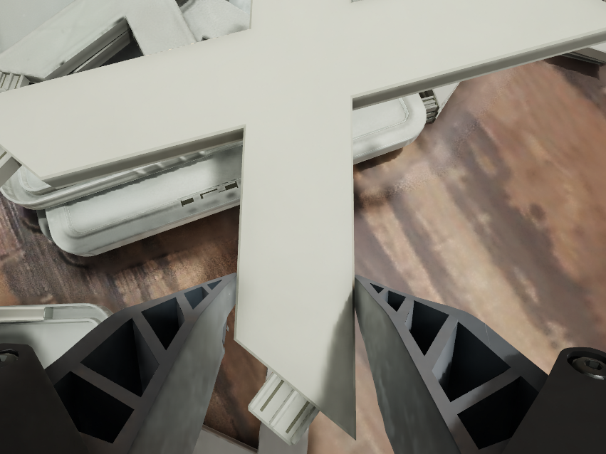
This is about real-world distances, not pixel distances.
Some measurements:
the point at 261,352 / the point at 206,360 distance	26 millimeters
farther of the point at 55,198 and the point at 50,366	The point at 55,198
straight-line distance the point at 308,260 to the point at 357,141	190 millimeters
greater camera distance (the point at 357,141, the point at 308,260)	The point at 357,141
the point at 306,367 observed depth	109 millimeters
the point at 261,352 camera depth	110 millimeters
